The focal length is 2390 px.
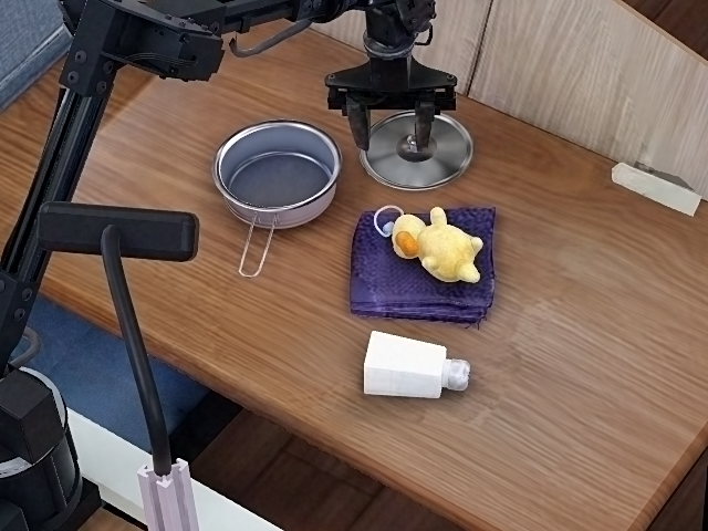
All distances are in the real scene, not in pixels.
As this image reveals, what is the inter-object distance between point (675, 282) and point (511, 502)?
240 millimetres

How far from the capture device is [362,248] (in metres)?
1.817

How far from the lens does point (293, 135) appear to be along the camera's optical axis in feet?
6.198

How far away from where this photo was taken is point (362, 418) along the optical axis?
5.629 feet

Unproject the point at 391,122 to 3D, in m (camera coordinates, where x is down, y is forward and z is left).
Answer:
(-0.115, 1.921, -0.030)

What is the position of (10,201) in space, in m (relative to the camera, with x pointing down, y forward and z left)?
(-0.050, 1.885, 0.271)

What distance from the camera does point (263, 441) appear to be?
257.8 centimetres

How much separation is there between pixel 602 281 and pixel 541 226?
7.3 cm

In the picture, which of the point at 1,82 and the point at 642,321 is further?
the point at 1,82

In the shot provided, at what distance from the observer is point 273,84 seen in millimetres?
1961

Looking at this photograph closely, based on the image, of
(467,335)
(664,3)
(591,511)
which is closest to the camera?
(591,511)

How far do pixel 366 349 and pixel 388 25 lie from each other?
23.9 cm

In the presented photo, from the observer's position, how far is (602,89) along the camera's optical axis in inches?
72.24

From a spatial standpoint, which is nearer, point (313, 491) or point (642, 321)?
point (642, 321)

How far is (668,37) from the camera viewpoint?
1.757m

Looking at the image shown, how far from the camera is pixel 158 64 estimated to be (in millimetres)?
1511

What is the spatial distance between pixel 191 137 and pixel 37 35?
16.5cm
